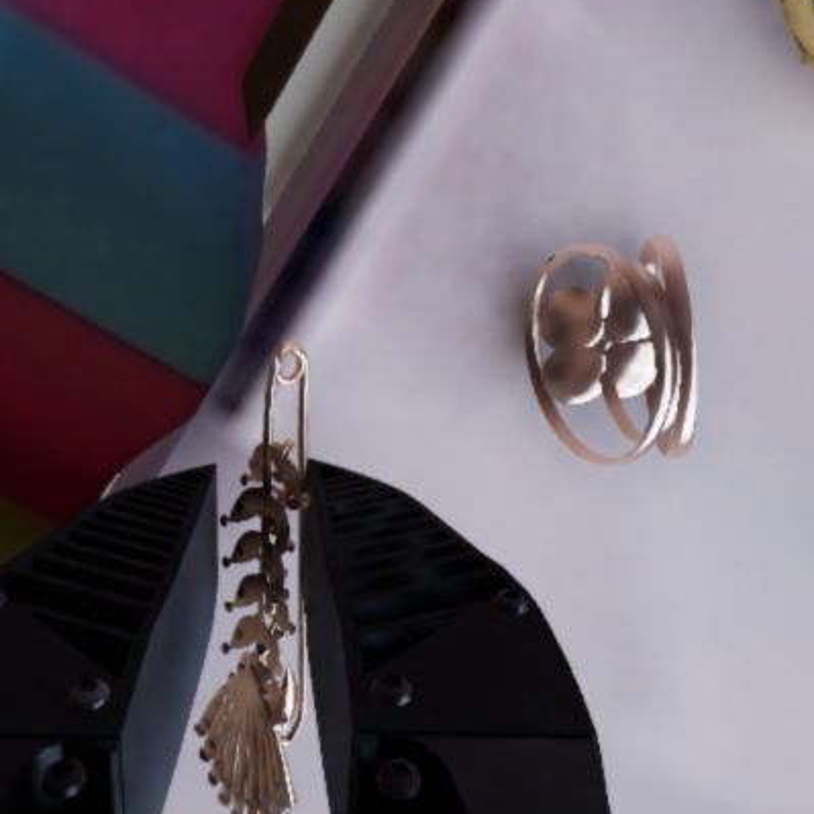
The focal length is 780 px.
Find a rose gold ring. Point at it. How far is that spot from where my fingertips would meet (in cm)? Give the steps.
Where the fingertips would meet: at (261, 537), depth ≈ 13.1 cm
Rose gold ring: at (598, 329), depth ≈ 15.9 cm
Forward = object depth − fingertip depth = 15.9 − 13.1 = 2.8 cm
Right of the fingertips ≈ 6.8 cm
Down from the fingertips ≈ -3.7 cm
Distance = √(forward² + right² + down²) = √(2.8² + 6.8² + (-3.7)²) = 8.2 cm
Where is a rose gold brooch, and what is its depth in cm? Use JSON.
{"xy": [251, 790], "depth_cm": 13.3}
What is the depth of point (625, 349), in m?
0.160
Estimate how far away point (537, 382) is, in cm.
16.8
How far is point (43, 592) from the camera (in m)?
0.094
